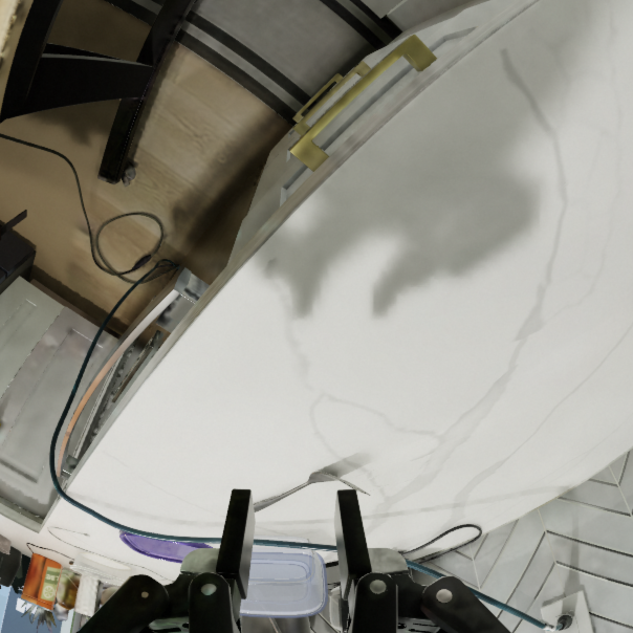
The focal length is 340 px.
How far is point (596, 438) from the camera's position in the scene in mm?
323

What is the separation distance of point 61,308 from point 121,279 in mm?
266

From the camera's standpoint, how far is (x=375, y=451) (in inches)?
10.67

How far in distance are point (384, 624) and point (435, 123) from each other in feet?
0.581

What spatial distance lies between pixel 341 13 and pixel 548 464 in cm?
111.2

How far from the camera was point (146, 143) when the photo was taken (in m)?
0.882

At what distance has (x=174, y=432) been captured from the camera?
0.797 ft

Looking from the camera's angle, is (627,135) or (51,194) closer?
(627,135)

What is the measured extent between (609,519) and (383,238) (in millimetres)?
602

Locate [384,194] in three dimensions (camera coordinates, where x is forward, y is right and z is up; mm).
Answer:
(147, 31, 55)

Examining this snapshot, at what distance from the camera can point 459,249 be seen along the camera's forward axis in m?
0.165

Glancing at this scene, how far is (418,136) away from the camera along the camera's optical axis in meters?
0.131

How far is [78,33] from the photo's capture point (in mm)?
613

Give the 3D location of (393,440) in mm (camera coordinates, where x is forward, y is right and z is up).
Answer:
(263, 64, -101)

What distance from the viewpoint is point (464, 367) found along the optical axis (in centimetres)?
21.7

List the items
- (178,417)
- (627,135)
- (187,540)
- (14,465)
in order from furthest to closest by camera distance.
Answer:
(14,465), (187,540), (178,417), (627,135)

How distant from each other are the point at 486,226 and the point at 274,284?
0.113 m

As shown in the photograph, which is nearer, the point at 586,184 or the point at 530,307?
the point at 586,184

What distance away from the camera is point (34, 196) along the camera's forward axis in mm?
907

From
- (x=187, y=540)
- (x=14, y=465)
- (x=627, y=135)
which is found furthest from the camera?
(x=14, y=465)

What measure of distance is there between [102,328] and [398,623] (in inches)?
25.73

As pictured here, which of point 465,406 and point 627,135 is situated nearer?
point 627,135

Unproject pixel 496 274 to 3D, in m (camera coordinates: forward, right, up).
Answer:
(0.174, 0.101, 0.024)
